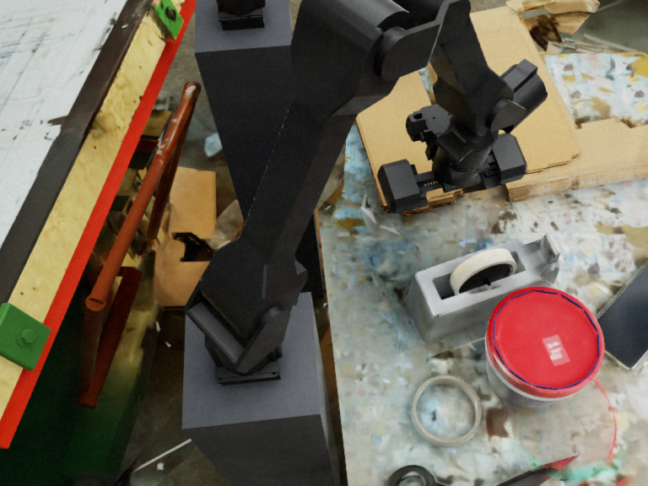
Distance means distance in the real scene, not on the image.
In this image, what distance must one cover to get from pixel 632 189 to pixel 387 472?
561 millimetres

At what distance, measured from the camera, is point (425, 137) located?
80.9 centimetres

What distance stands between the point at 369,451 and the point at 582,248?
0.419m

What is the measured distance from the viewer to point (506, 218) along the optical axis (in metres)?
0.951

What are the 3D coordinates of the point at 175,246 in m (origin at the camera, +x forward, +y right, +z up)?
(1.770, -0.393, -0.010)

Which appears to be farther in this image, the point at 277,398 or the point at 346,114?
the point at 277,398

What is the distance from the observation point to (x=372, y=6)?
43.3 cm

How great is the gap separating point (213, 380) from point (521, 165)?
1.499 ft

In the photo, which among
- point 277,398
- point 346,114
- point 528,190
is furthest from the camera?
point 528,190

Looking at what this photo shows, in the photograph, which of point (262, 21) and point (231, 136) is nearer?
point (262, 21)

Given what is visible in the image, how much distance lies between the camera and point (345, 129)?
0.501m

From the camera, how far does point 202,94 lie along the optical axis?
2.077 m

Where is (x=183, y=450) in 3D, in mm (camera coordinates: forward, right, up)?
(1508, -318, -472)

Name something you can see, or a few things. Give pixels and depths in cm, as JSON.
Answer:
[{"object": "black phone", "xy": [640, 302], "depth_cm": 86.2}, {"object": "beige tape roll", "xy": [440, 443], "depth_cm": 77.5}]

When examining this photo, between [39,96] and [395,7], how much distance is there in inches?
28.06

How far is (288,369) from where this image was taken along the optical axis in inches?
27.40

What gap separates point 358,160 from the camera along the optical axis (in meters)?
1.021

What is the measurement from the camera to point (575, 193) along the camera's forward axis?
0.967 m
